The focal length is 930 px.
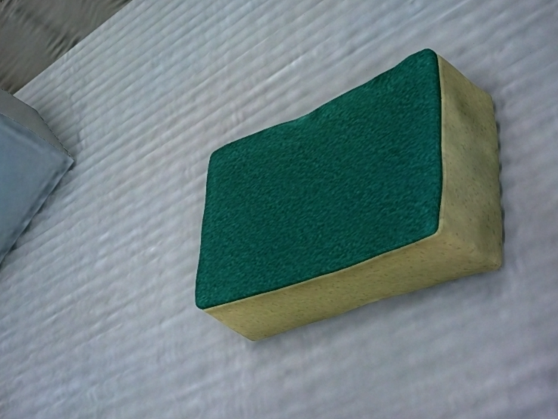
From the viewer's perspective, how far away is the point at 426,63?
0.946 ft

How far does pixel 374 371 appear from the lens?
0.287m

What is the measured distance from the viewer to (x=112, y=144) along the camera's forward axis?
1.522 ft

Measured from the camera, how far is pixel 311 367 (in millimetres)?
307

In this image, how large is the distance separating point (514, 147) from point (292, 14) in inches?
5.95

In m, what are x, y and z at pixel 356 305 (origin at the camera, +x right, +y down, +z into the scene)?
(0.025, 0.031, 0.303)

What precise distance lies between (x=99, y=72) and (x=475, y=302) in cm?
30.2

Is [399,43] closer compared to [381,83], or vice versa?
[381,83]

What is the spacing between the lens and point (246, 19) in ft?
1.415

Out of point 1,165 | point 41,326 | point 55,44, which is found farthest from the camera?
point 55,44

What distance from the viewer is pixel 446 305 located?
0.281 metres

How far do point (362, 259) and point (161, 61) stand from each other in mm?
229

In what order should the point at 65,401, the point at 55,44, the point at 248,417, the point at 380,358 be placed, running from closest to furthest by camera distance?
1. the point at 380,358
2. the point at 248,417
3. the point at 65,401
4. the point at 55,44

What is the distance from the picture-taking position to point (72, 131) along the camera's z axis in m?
0.502

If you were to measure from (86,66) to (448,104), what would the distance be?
0.292 metres

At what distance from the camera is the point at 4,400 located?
0.427 m

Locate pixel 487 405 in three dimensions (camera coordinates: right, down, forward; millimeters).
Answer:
(57, 54, 256)

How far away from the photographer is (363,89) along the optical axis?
305 mm

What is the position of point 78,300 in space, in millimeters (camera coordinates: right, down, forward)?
(-92, 41, 423)

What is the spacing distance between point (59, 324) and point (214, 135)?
11.3 centimetres

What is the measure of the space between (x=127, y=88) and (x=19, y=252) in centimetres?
10.1

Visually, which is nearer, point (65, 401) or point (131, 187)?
point (65, 401)

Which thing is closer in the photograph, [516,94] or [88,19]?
[516,94]
